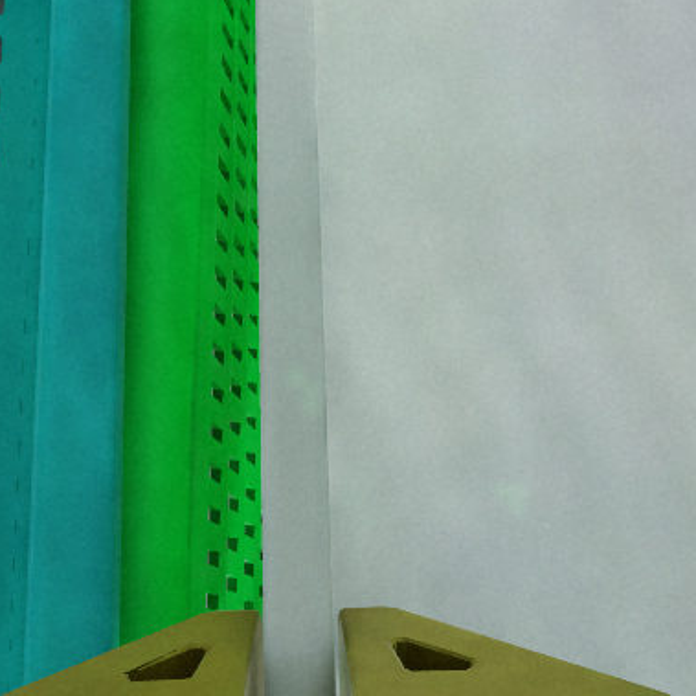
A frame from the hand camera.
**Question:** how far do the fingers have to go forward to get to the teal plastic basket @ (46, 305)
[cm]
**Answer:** 8 cm

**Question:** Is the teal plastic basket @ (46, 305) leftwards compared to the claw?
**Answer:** yes

